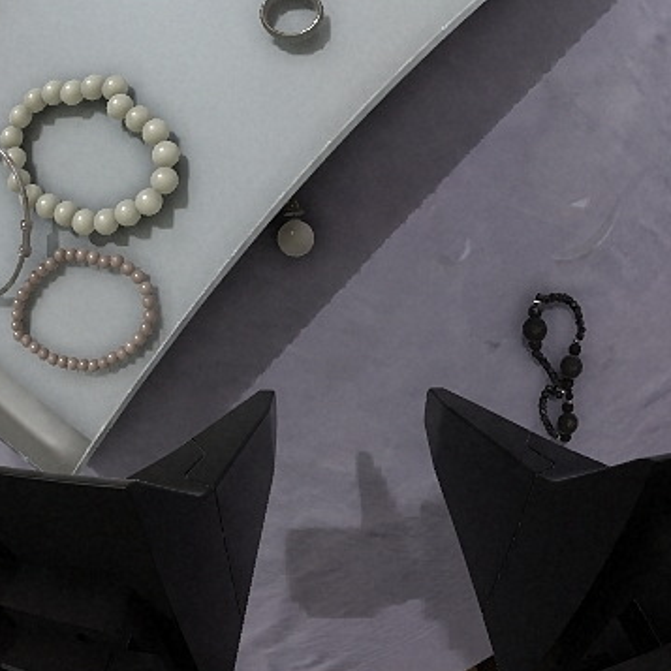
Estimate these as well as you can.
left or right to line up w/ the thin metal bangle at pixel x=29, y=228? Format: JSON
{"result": "left"}
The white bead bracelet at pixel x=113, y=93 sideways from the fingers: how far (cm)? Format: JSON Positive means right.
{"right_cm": -8.2}
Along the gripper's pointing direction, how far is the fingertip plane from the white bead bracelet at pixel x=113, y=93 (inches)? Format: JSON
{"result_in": 2.2}
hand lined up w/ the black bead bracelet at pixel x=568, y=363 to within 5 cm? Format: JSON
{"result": false}
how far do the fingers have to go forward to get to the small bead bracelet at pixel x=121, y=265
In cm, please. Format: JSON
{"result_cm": 5.8}
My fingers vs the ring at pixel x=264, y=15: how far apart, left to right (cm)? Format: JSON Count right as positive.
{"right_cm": -2.7}
